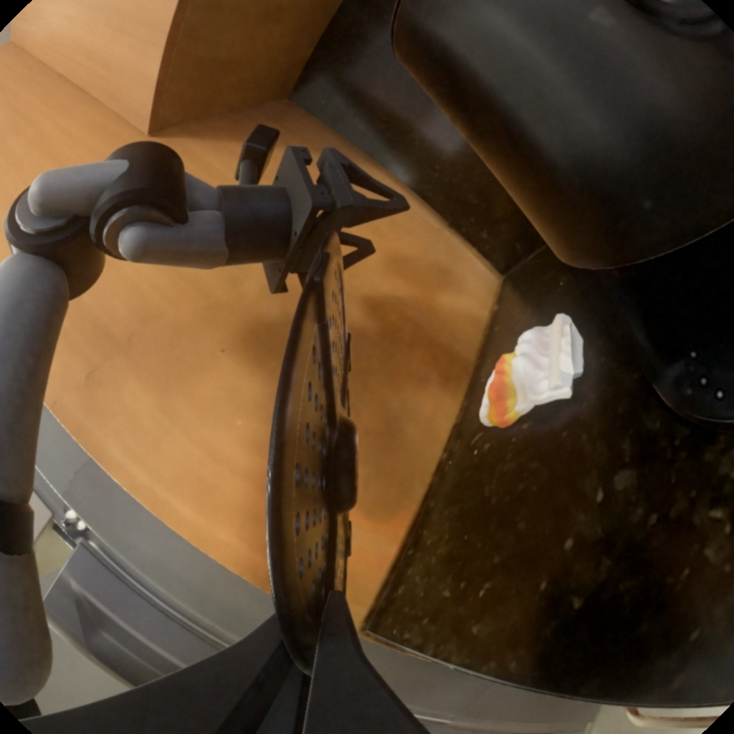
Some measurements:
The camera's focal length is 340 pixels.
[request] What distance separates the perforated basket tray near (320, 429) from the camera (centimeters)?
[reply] 8.9 centimetres
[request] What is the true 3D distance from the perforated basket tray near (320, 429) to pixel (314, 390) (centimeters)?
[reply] 1.5 centimetres
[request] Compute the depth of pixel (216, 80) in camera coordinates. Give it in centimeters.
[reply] 33.8 centimetres
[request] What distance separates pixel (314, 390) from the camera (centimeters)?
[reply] 7.9 centimetres
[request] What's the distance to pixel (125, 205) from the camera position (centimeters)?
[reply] 12.6 centimetres
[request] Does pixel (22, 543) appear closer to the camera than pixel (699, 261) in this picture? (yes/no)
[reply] yes
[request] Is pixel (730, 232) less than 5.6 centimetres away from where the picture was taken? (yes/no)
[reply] no
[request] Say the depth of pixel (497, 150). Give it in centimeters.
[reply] 10.5 centimetres
